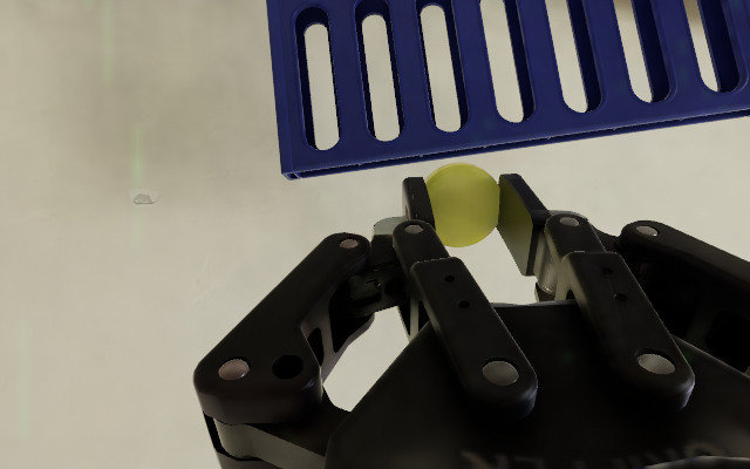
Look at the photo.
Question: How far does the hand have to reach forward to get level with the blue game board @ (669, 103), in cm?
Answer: approximately 7.3 centimeters

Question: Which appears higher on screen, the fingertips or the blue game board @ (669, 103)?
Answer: the blue game board @ (669, 103)

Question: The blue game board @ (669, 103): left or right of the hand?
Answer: right

